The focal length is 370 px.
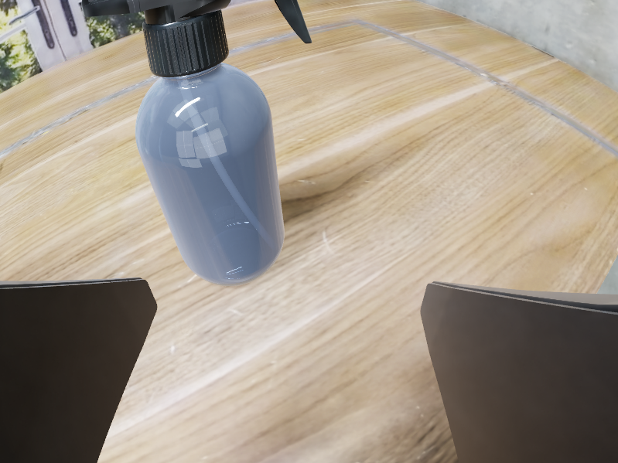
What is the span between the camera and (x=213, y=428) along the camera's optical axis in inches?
6.06

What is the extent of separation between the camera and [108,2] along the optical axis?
96mm

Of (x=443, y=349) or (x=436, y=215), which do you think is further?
(x=436, y=215)

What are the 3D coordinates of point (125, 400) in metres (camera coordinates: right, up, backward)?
(-0.095, -0.087, -0.161)

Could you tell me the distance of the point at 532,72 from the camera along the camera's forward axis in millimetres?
413

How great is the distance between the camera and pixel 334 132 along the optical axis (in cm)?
30.5

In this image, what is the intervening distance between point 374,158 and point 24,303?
0.262 metres

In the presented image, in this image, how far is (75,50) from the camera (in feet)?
1.666

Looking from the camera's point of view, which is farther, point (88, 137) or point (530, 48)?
point (530, 48)

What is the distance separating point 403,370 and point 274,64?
0.367m

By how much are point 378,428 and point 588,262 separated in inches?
7.26

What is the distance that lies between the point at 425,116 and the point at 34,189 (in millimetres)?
373

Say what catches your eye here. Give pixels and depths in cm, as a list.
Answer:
- spray bottle (209, 160): 13.3 cm

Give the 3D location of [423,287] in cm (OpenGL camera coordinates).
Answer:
(6.5, -3.3, -20.2)

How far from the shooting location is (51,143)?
1.059 ft

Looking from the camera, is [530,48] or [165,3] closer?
[165,3]

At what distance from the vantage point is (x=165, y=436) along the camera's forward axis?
0.150m

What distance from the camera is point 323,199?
0.827ft
